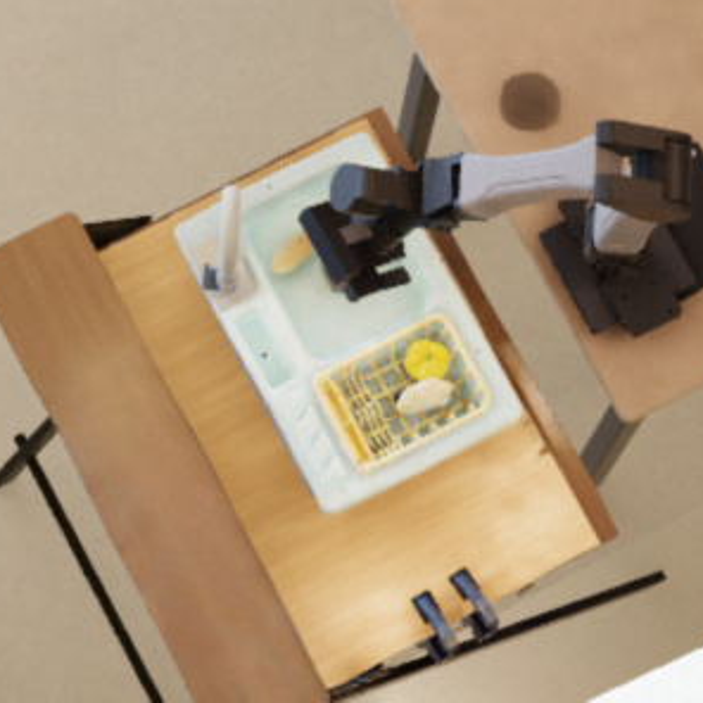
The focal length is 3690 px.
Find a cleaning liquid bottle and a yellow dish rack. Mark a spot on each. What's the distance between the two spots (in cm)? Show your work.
Cleaning liquid bottle: at (428, 397), depth ≈ 428.3 cm
Yellow dish rack: at (350, 431), depth ≈ 434.0 cm
Offset across the image ≈ 9.7 cm
Depth offset = 434.0 - 428.3 = 5.7 cm
Distance = √(offset across the image² + depth offset²) = √(9.7² + 5.7²) = 11.3 cm
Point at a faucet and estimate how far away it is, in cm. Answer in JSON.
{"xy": [219, 276], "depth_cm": 428.0}
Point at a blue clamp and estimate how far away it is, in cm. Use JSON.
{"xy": [426, 602], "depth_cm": 432.9}
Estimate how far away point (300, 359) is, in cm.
432.5
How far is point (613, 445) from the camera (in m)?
4.771
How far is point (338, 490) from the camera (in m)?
4.292
